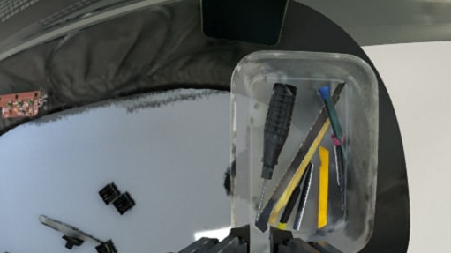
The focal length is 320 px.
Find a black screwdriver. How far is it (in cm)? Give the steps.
Location: (279, 116)
Endpoints: (256, 221), (286, 83)
Apparent size = √((286 − 256)² + (221 − 83)²) = 141 px
True size ≈ 12.2 cm
Depth = focal length × true size / apparent size = 320 × 12.2 / 141 = 27.7 cm
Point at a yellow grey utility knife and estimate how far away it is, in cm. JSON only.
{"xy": [266, 213], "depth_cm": 28.0}
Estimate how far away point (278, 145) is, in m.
0.265
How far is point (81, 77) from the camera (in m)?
0.274
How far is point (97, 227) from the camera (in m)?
0.291
